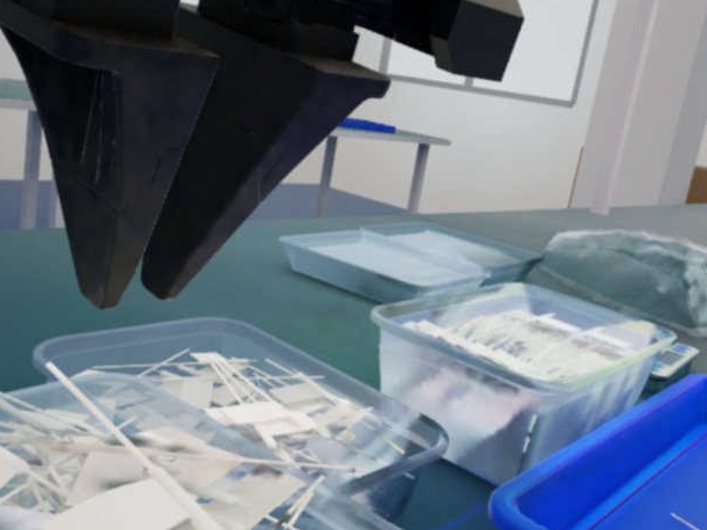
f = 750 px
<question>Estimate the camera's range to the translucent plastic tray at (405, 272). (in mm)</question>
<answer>approx. 718 mm</answer>
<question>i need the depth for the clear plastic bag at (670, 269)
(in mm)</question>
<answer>approx. 692 mm</answer>
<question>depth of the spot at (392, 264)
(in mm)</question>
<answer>approx. 742 mm</answer>
